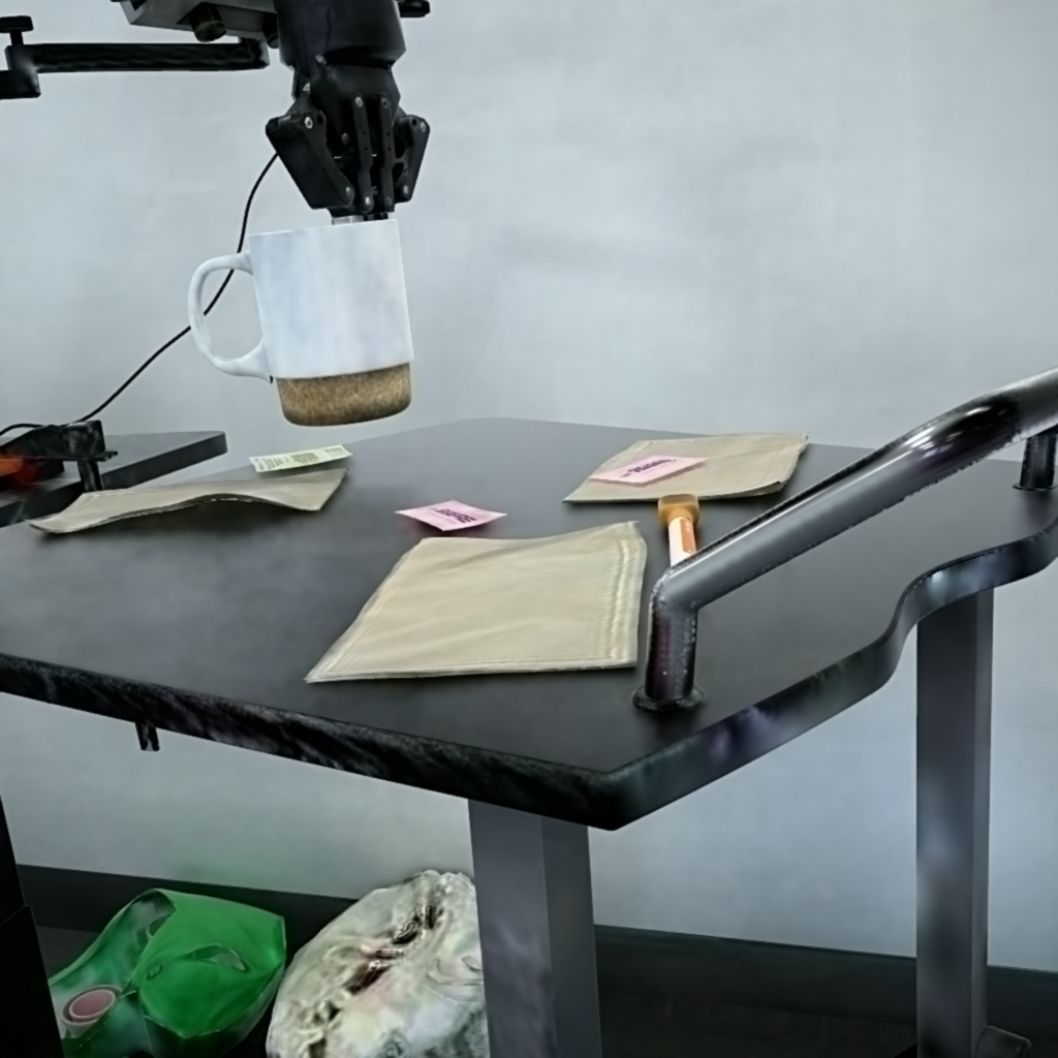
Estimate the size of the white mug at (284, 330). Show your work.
Actual size ~ 12.7 cm
Opposite edges: (195, 341), (407, 316)
Size in the image = sqrt((407 - 195)**2 + (341 - 316)**2) = 213 px
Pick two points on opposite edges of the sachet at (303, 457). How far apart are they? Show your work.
Actual size ~ 6.2 cm
Opposite edges: (254, 464), (348, 452)
Size in the image = sqrt((348 - 254)**2 + (464 - 452)**2) = 95 px
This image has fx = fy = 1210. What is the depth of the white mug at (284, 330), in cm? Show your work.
Depth = focal length * actual size / size in the image = 1210 * 12.7 / 213 = 72.1 cm
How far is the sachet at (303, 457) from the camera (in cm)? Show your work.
Depth = focal length * actual size / size in the image = 1210 * 6.2 / 95 = 79.0 cm
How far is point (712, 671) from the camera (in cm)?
36.8
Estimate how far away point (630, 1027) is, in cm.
171.5
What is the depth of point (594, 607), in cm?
43.4
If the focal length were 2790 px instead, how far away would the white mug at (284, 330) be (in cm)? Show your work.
Depth = focal length * actual size / size in the image = 2790 * 12.7 / 213 = 166.4 cm
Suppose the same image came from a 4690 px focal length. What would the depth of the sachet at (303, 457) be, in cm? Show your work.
Depth = focal length * actual size / size in the image = 4690 * 6.2 / 95 = 306.1 cm
